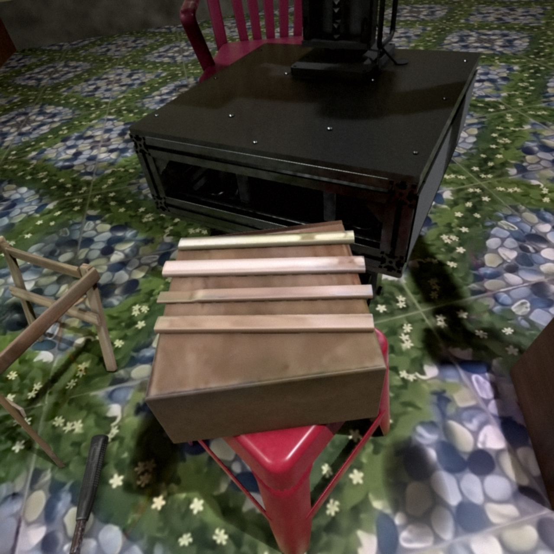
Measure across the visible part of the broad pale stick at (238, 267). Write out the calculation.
True size ≈ 24.5 cm
Opposite edges: (162, 269), (364, 264)
Size in the image = √((364 − 162)² + (269 − 264)²) = 202 px
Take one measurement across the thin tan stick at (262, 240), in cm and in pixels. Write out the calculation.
True size ≈ 22.9 cm
Opposite edges: (178, 244), (354, 236)
Size in the image = √((354 − 178)² + (244 − 236)²) = 176 px
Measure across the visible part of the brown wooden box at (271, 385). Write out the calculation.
True size ≈ 23.1 cm
Opposite edges: (146, 389), (383, 383)
Size in the image = √((383 − 146)² + (389 − 383)²) = 237 px
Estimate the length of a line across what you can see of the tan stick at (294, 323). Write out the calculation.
True size ≈ 23.0 cm
Opposite edges: (155, 324), (373, 323)
Size in the image = √((373 − 155)² + (324 − 323)²) = 218 px
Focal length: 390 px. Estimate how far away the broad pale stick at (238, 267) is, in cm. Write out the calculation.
Depth = focal length × true size ÷ size in the image = 390 × 24.5 ÷ 202 = 47.3 cm
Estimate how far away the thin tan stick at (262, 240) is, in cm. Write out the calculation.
Depth = focal length × true size ÷ size in the image = 390 × 22.9 ÷ 176 = 50.7 cm
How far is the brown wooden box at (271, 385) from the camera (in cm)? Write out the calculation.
Depth = focal length × true size ÷ size in the image = 390 × 23.1 ÷ 237 = 38.0 cm
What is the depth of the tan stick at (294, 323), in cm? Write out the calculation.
Depth = focal length × true size ÷ size in the image = 390 × 23.0 ÷ 218 = 41.1 cm
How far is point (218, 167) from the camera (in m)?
0.66
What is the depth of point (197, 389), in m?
0.37
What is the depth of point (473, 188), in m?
1.18
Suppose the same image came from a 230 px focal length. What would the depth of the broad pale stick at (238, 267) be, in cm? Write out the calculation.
Depth = focal length × true size ÷ size in the image = 230 × 24.5 ÷ 202 = 27.9 cm
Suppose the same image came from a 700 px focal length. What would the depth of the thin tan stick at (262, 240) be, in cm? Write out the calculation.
Depth = focal length × true size ÷ size in the image = 700 × 22.9 ÷ 176 = 91.1 cm
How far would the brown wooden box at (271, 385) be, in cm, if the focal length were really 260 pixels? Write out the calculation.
Depth = focal length × true size ÷ size in the image = 260 × 23.1 ÷ 237 = 25.3 cm
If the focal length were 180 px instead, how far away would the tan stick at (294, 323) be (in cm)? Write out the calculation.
Depth = focal length × true size ÷ size in the image = 180 × 23.0 ÷ 218 = 19.0 cm
